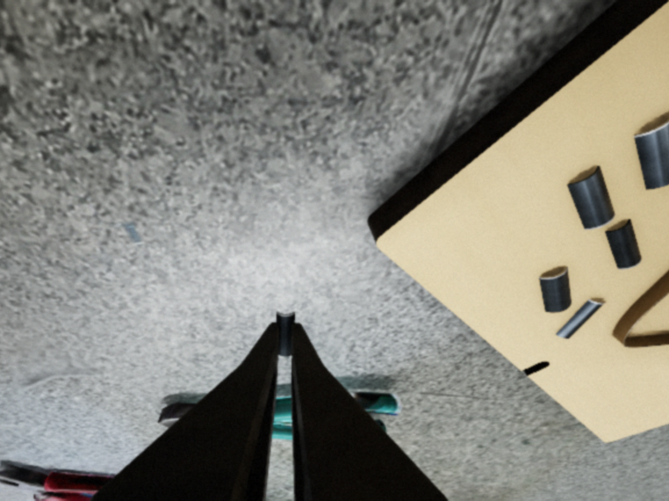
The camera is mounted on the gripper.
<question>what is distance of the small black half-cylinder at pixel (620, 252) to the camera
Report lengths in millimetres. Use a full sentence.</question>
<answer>The scene depth at the small black half-cylinder at pixel (620, 252) is 131 mm.</answer>
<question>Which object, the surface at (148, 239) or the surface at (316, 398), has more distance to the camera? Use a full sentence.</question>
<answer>Comparing the surface at (148, 239) with the surface at (316, 398), the object at greater depth is the surface at (148, 239).</answer>
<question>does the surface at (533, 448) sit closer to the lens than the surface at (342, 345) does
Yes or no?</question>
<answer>no</answer>
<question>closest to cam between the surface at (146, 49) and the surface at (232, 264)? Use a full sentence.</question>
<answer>Between the surface at (146, 49) and the surface at (232, 264), the lens is nearest to the surface at (146, 49).</answer>
